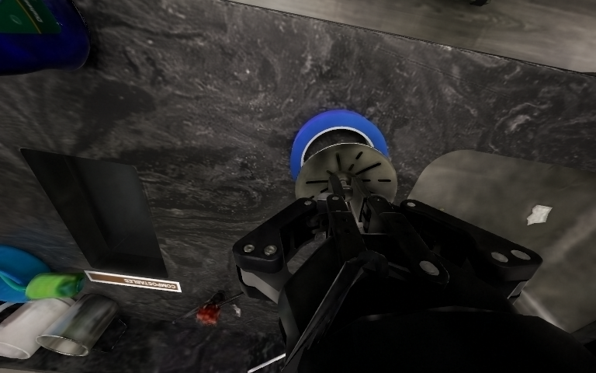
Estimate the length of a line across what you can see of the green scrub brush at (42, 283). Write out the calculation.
Real size ≈ 4.1 cm
Edges: (42, 272), (43, 298)
Size in pixels = √((43 - 42)² + (298 - 272)²) = 26 px
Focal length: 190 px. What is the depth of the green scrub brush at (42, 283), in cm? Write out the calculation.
Distance = focal length · real size / size in pixels = 190 · 4.1 / 26 = 30.0 cm
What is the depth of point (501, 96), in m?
0.193
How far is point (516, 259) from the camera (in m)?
0.078
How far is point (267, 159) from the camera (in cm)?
23.8
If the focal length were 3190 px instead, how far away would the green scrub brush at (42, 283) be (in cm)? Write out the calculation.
Distance = focal length · real size / size in pixels = 3190 · 4.1 / 26 = 503.0 cm
